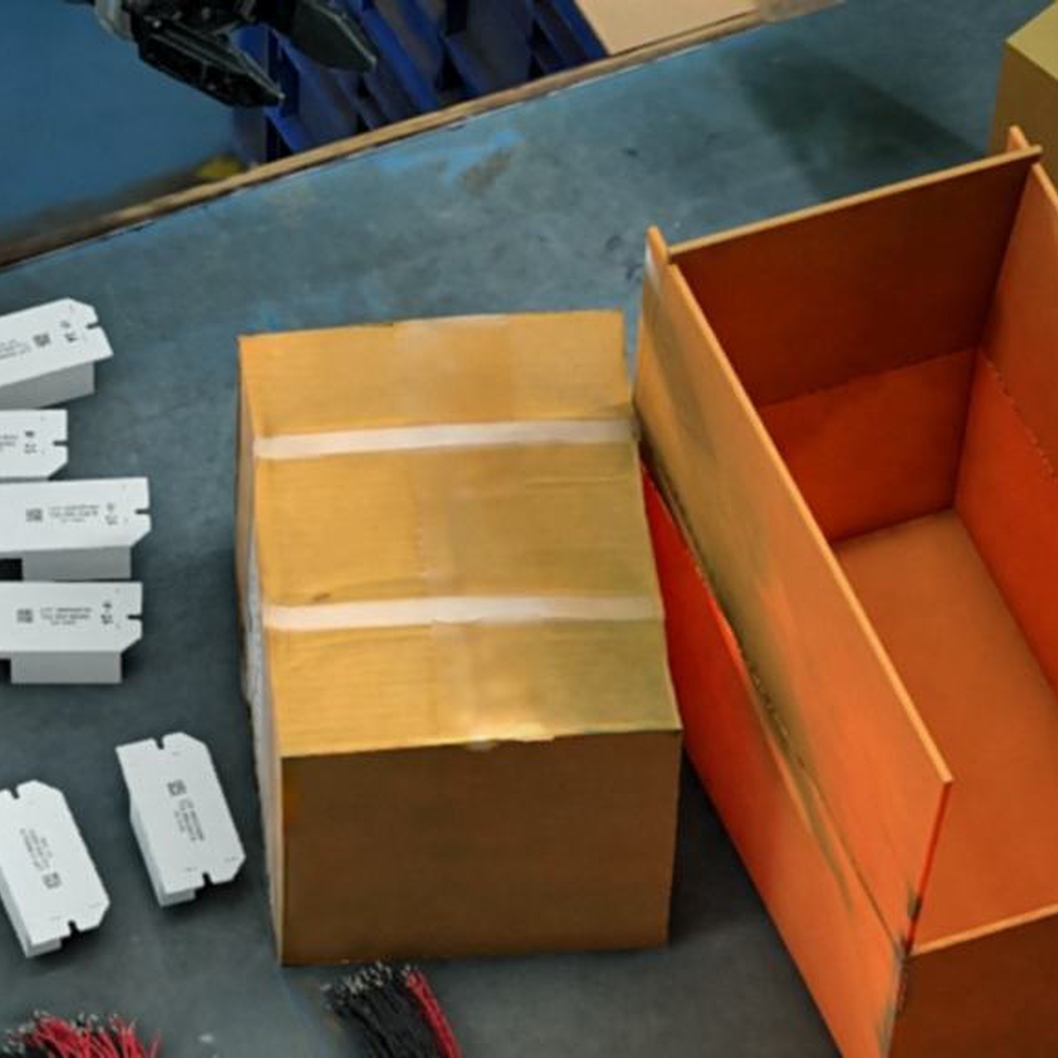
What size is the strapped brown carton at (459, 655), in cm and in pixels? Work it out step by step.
Real size ≈ 28.7 cm
Opposite edges: (431, 320), (485, 956)
Size in the image = √((485 − 431)² + (956 − 320)²) = 638 px
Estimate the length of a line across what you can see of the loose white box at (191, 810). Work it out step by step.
Real size ≈ 4.4 cm
Opposite edges: (134, 830), (224, 799)
Size in the image = √((224 − 134)² + (830 − 799)²) = 95 px
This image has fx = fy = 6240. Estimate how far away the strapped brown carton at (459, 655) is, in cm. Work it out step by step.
Depth = focal length × real size / size in the image = 6240 × 28.7 / 638 = 280.7 cm
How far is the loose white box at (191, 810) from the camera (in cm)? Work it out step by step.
Depth = focal length × real size / size in the image = 6240 × 4.4 / 95 = 289.0 cm
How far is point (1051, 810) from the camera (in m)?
2.851
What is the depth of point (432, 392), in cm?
279.5
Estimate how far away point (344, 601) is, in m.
2.729
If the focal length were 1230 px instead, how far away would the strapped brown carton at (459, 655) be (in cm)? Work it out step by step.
Depth = focal length × real size / size in the image = 1230 × 28.7 / 638 = 55.3 cm
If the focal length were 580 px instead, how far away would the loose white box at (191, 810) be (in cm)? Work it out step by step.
Depth = focal length × real size / size in the image = 580 × 4.4 / 95 = 26.9 cm
